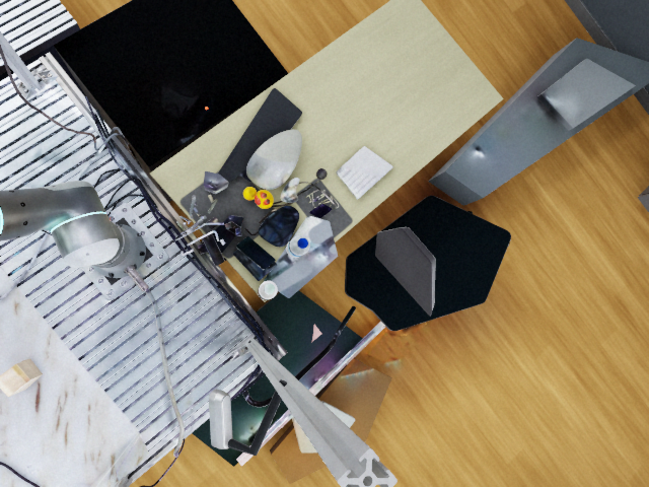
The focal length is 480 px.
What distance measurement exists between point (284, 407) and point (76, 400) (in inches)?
35.85

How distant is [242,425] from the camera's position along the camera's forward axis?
200.3cm

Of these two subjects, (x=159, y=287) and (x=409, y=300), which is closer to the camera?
(x=159, y=287)

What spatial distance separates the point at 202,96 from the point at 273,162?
0.390 meters

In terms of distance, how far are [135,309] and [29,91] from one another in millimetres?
731

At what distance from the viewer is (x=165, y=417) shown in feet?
4.779

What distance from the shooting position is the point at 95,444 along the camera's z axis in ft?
4.618

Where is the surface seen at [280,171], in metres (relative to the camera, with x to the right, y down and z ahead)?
(-0.145, -0.236, 1.594)

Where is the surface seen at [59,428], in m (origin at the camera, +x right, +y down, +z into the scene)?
(-0.764, 0.533, 1.393)

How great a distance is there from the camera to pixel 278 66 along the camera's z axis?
1.789 metres

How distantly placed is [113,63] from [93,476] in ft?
4.335

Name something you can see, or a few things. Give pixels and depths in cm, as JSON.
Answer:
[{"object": "yellow toy", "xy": [262, 199], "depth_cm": 156.7}, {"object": "wooden block", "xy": [20, 372], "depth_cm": 128.2}, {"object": "black box", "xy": [265, 262], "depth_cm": 155.9}, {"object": "white square", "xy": [365, 175], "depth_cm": 169.9}, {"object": "dark pouch", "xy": [281, 224], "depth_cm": 160.9}]

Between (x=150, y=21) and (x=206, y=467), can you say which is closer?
(x=150, y=21)

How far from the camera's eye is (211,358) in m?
1.506

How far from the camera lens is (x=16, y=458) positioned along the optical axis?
1362 mm

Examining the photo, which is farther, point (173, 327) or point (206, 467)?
point (206, 467)

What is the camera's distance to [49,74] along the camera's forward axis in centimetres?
149.2

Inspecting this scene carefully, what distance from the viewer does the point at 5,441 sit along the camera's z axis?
4.465ft
